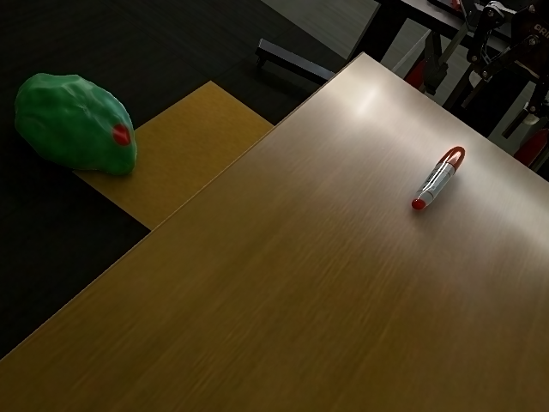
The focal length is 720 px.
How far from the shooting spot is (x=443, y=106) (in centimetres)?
116.7

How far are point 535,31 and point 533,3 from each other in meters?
0.027

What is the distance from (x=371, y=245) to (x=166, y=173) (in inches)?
44.99

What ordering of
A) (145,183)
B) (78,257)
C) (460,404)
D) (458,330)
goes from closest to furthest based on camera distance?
(460,404)
(458,330)
(78,257)
(145,183)

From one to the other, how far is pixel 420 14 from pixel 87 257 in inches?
33.02

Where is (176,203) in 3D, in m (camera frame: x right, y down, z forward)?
(-0.226, -0.005, 1.673)

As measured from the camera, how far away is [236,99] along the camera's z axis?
2.065 m

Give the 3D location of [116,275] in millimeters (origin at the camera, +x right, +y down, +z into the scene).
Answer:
(-109, 48, 502)

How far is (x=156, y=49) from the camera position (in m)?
2.073

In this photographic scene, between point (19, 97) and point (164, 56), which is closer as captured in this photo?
point (19, 97)

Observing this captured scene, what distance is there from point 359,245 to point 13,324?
0.865 m

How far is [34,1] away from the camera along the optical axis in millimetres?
1986

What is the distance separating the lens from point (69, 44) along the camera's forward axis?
1.918 m

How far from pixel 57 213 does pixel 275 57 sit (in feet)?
3.074

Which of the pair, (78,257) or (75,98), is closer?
(78,257)

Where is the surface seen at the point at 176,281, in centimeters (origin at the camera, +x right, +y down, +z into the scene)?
(-7.0, 5.4, 52.1)

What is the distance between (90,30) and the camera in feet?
6.566

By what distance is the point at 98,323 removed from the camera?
1.538 feet

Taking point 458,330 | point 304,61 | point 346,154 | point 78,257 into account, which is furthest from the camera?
point 304,61

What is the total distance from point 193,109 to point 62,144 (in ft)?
1.594

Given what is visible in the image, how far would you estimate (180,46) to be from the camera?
2.135 metres

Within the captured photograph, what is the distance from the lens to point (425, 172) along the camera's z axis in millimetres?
773

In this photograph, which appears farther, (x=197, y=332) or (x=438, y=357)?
(x=438, y=357)
